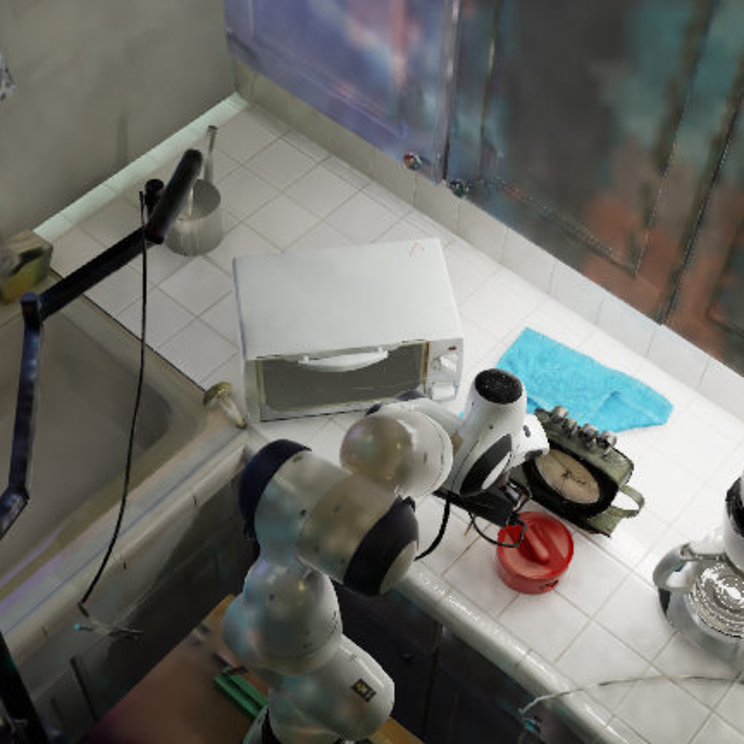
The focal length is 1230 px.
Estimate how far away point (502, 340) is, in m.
2.241
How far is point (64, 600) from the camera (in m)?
1.899
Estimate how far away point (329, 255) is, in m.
2.082
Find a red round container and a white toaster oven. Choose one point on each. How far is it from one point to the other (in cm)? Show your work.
Red round container: at (529, 570), depth ≈ 190.1 cm
White toaster oven: at (364, 316), depth ≈ 200.7 cm
Gap across the image ≈ 47.6 cm
Depth gap = 200.7 - 190.1 = 10.6 cm
Distance = √(gap across the image² + depth gap²) = √(47.6² + 10.6²) = 48.8 cm
